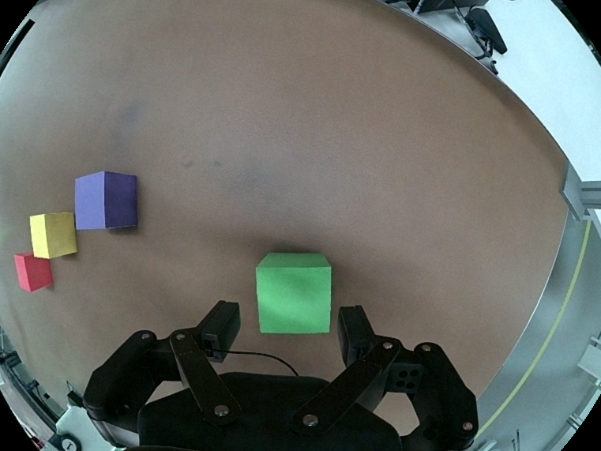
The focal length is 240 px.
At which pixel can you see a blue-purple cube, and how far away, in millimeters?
(93, 197), 184 millimeters

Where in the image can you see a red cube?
(41, 272)

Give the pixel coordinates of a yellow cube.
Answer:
[54,239]

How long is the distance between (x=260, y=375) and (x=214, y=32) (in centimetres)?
35.3

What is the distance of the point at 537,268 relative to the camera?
0.245 m

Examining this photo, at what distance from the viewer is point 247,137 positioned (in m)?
0.236

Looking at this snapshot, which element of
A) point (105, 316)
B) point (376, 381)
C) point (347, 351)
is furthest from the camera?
point (105, 316)

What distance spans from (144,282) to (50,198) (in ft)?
0.854

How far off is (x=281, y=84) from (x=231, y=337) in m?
0.245

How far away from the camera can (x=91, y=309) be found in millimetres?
257

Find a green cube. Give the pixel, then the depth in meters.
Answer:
[283, 282], 0.185 meters

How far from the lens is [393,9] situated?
21.6 centimetres

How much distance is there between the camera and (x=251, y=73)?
0.229m

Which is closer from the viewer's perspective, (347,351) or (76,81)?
(347,351)

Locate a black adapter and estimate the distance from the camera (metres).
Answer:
[481, 26], 0.205 metres

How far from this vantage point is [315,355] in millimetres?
255

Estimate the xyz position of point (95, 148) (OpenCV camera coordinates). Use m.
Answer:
(-0.292, -0.109, 0.236)

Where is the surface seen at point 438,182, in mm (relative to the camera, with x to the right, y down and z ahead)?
(158, -49, 237)

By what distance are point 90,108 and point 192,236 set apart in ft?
0.914

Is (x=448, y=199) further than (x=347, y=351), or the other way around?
(x=448, y=199)

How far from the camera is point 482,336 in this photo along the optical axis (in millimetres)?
254

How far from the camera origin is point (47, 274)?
0.243m
